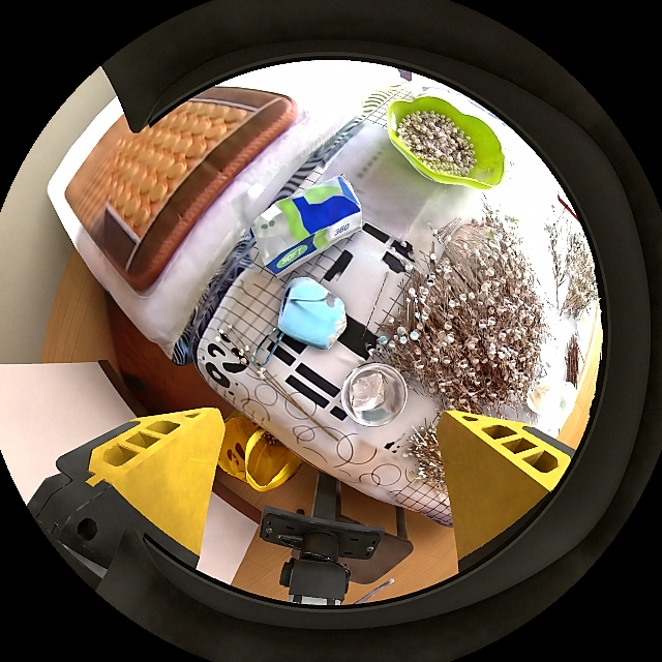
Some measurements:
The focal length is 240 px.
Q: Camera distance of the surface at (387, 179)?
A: The camera is 0.350 m from the surface at (387, 179).
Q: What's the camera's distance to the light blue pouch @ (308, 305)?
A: It's 0.317 m away.
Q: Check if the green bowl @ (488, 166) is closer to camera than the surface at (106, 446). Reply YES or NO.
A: NO
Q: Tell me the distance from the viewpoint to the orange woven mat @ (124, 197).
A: 0.342 m from the camera.
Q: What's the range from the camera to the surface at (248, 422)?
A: Approximately 0.600 m.
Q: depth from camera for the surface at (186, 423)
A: The depth is 0.072 m.
